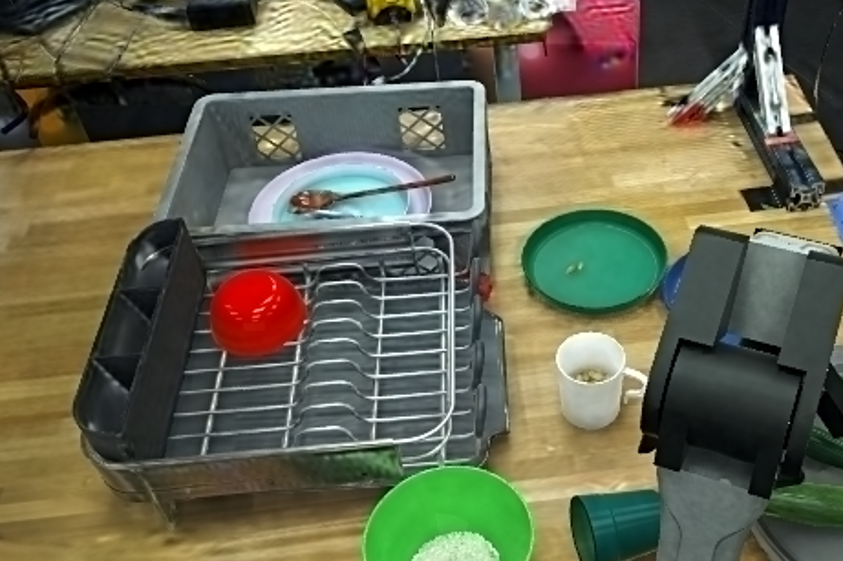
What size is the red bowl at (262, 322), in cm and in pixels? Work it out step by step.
True span ~ 10.4 cm
Opposite edges: (210, 313), (306, 313)
Span in pixels = 306 - 210 = 96 px
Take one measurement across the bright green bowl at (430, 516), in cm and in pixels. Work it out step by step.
True span ~ 15.8 cm
Opposite edges: (362, 543), (533, 543)
Span in pixels = 533 - 362 = 171 px
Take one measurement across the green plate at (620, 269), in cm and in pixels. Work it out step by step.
True span ~ 18.5 cm
Opposite edges: (521, 261), (667, 261)
Span in pixels = 667 - 521 = 146 px
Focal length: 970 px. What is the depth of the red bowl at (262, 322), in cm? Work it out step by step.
Depth = focal length * true span / span in pixels = 970 * 10.4 / 96 = 105.1 cm
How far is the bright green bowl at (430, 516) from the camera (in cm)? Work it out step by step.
Depth = focal length * true span / span in pixels = 970 * 15.8 / 171 = 89.6 cm
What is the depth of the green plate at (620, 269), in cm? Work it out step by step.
Depth = focal length * true span / span in pixels = 970 * 18.5 / 146 = 122.9 cm
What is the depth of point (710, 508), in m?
0.544
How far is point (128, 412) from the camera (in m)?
0.901
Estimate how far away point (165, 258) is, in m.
1.118
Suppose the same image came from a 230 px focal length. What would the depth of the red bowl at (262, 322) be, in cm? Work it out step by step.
Depth = focal length * true span / span in pixels = 230 * 10.4 / 96 = 24.9 cm
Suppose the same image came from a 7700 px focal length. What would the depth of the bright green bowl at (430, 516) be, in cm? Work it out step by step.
Depth = focal length * true span / span in pixels = 7700 * 15.8 / 171 = 711.5 cm
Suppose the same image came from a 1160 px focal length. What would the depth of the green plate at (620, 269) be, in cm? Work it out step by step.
Depth = focal length * true span / span in pixels = 1160 * 18.5 / 146 = 147.0 cm
